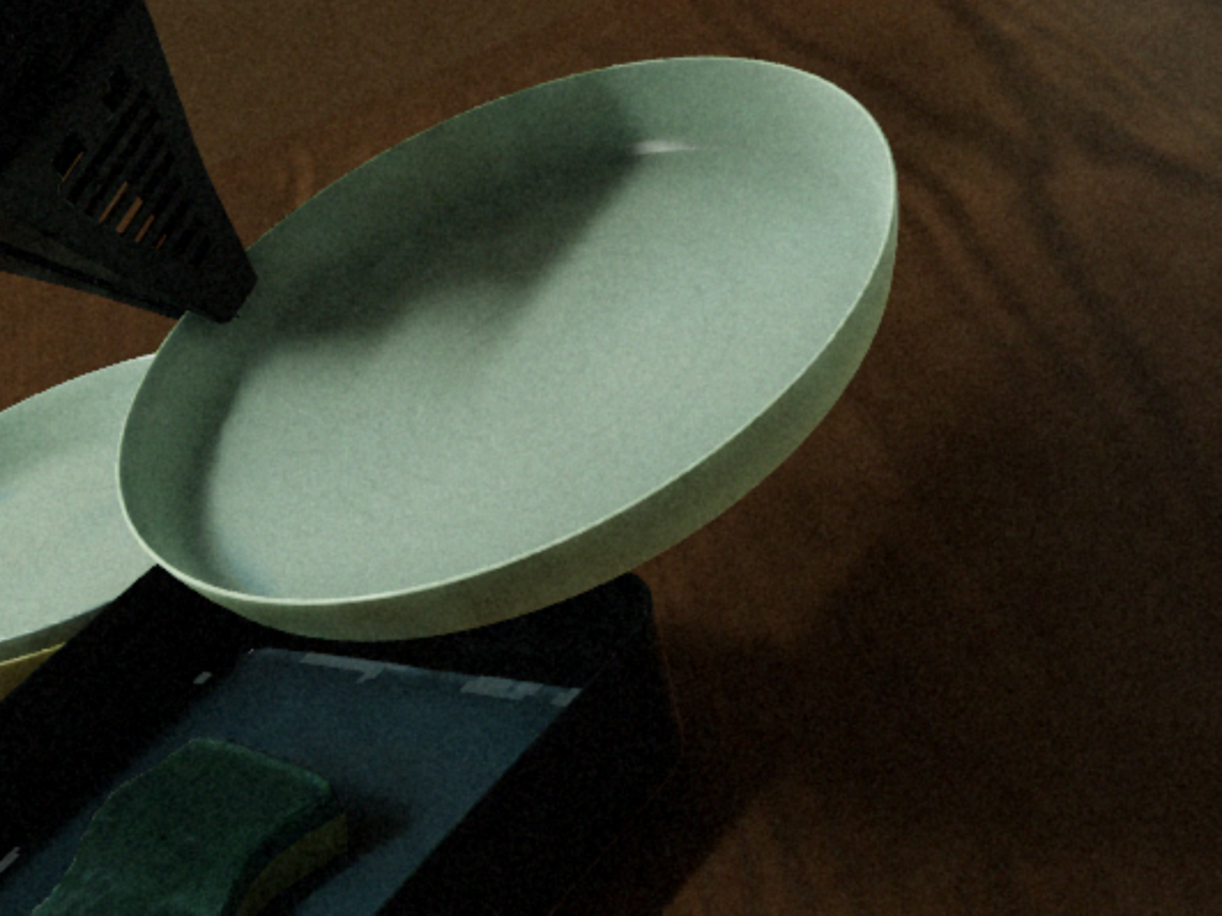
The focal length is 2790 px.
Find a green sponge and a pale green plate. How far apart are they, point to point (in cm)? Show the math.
Green sponge: pixel (136, 852), depth ≈ 70.5 cm
Pale green plate: pixel (413, 399), depth ≈ 63.0 cm
Gap across the image ≈ 13.7 cm
Depth gap = 70.5 - 63.0 = 7.5 cm
Distance = √(gap across the image² + depth gap²) = √(13.7² + 7.5²) = 15.6 cm
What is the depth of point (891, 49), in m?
1.067
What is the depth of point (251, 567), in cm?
60.4
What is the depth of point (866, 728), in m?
0.680
